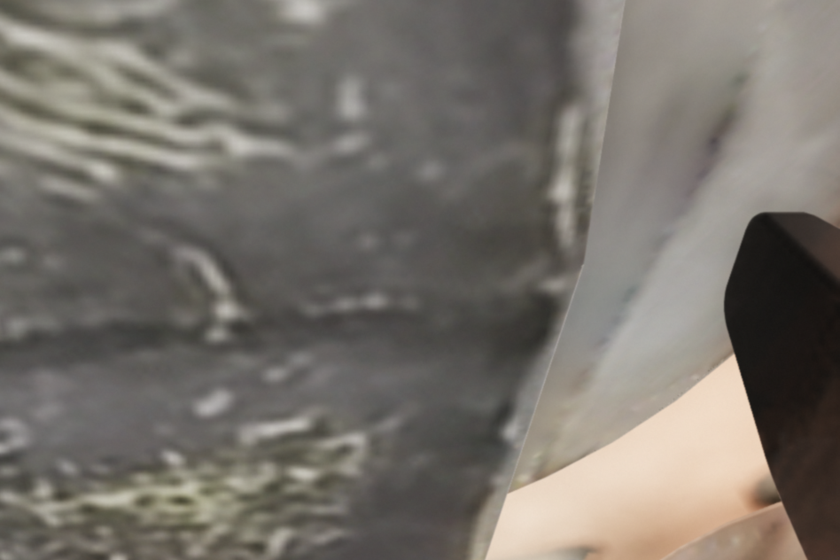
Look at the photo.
point (423, 107) lateral side vs the fingertips = Right.
point (423, 107) forward offset from the fingertips along the approach axis = 6 mm.
lens-to-point (183, 171) distance = 91 mm.
